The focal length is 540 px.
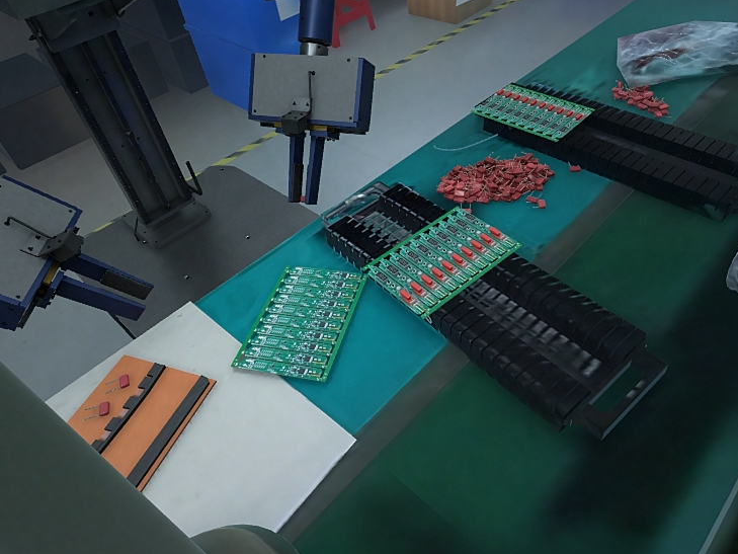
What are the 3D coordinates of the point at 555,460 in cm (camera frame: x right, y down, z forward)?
(17.9, 17.6, 51.1)

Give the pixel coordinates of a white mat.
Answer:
(265,475)

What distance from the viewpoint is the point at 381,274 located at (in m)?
0.663

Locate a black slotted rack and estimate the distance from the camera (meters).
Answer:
[504, 318], 0.621 meters

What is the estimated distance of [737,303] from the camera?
60.4 cm

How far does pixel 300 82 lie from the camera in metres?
0.687

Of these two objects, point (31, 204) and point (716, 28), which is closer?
point (31, 204)

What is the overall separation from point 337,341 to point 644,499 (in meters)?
0.349

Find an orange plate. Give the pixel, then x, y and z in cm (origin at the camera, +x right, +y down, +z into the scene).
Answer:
(162, 403), at (-22.6, 13.9, 61.5)

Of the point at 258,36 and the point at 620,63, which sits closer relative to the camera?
the point at 620,63

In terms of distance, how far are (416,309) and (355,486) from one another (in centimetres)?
20.2

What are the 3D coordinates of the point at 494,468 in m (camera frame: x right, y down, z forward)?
(0.121, 0.183, 0.515)

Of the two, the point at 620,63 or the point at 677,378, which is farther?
the point at 620,63

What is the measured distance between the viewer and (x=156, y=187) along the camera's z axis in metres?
1.377

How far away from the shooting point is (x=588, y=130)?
0.864 metres

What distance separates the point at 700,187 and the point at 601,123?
0.674 ft

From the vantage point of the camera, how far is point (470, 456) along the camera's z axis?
1.729 feet

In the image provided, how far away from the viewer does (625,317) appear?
2.014 ft

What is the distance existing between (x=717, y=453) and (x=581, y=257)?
28.0cm

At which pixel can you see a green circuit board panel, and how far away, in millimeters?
(415,274), 659 millimeters

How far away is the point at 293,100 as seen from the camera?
0.691 metres
